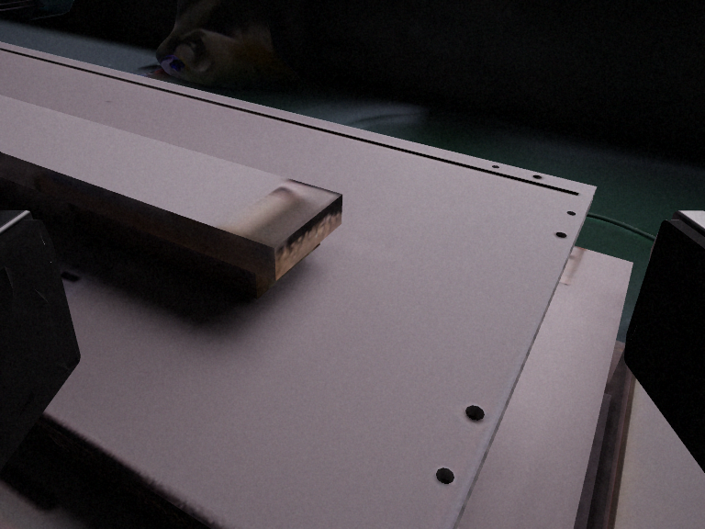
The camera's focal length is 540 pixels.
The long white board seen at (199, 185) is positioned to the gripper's left.
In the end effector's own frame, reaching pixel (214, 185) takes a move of 2.8 in left, 2.1 in down and 8.0 in forward.
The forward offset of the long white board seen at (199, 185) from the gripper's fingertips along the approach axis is 8.0 in.
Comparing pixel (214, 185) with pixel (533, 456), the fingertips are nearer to pixel (214, 185).
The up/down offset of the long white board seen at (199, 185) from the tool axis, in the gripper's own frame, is 2.1 in down.
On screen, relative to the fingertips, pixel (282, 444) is lower.
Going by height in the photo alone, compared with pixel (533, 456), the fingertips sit higher.
